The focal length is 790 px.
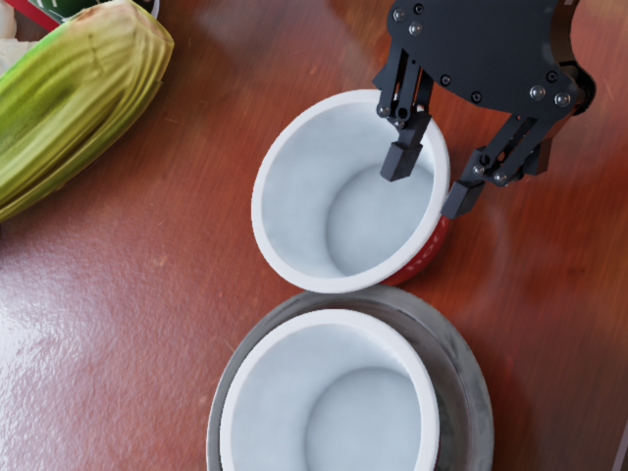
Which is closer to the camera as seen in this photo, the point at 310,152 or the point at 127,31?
the point at 310,152

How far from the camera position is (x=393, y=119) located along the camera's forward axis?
0.36 m

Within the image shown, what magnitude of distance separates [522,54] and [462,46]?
2.6 cm

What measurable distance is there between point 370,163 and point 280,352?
5.24 inches

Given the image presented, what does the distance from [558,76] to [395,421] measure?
0.627 feet

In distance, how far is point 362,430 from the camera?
0.41 m

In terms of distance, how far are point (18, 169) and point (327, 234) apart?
237mm

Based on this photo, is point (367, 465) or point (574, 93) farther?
point (367, 465)

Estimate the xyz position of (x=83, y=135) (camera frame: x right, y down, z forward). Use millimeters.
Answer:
(-162, -70, 555)

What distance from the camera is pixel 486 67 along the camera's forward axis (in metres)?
0.32

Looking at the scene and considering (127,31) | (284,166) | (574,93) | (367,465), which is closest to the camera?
(574,93)

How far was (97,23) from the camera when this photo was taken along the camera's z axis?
0.53m

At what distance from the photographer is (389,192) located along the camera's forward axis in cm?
45.6

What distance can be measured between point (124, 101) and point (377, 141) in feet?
0.66

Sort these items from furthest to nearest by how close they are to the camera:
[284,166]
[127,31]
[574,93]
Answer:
1. [127,31]
2. [284,166]
3. [574,93]

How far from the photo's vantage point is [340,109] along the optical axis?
428 mm

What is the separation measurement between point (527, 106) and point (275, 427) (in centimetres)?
20.6

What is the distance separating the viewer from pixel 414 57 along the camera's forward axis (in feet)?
1.11

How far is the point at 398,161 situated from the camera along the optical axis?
35.9cm

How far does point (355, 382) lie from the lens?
420 mm

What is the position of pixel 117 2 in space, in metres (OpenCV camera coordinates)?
(-0.133, -0.157, 0.531)

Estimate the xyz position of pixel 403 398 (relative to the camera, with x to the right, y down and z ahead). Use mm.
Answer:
(46, 84, 405)
